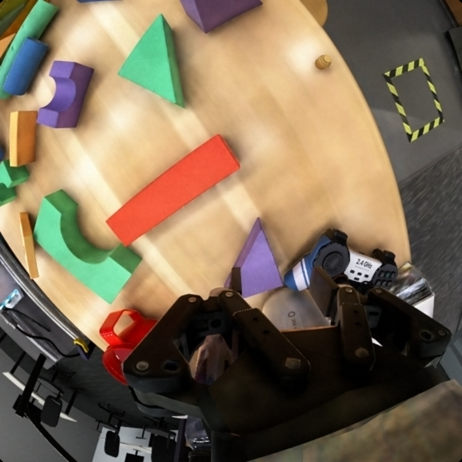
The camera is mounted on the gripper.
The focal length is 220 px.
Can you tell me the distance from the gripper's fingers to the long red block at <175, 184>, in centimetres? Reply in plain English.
The separation between the fingertips and the long red block at <175, 184> measures 11.9 cm.
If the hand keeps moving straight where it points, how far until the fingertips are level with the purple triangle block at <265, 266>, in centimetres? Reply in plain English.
Along the tool axis, the purple triangle block at <265, 266> sits beyond the tool tip by 6.7 cm.
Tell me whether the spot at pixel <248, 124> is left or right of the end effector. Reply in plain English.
Relative to the gripper, the spot at pixel <248, 124> is on the left.
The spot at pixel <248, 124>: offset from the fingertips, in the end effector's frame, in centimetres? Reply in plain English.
In the end effector's own frame, reaching the spot at pixel <248, 124> takes a move of 1.6 cm to the left, 12.7 cm up and 8.0 cm forward.
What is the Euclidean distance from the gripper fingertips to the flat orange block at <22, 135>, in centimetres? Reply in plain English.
The distance from the fingertips to the flat orange block at <22, 135> is 34.2 cm.
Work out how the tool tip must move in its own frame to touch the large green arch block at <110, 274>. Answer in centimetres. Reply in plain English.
The fingertips will meet the large green arch block at <110, 274> after a gripper-frame move of 18.1 cm to the left, 3.7 cm down and 7.2 cm forward.
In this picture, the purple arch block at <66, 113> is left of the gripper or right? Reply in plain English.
To reach the purple arch block at <66, 113>, the hand has to go left.
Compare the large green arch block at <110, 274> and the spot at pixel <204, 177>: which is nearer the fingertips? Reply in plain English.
Of the large green arch block at <110, 274> and the spot at pixel <204, 177>, the one with less distance to the fingertips is the spot at pixel <204, 177>.
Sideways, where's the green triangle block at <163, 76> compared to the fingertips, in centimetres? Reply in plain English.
The lateral move that lines the hand up with the green triangle block at <163, 76> is 9.3 cm to the left.
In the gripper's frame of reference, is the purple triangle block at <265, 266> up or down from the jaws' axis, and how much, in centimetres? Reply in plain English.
The up/down offset of the purple triangle block at <265, 266> from the tool axis, in the gripper frame, is 2.0 cm down.
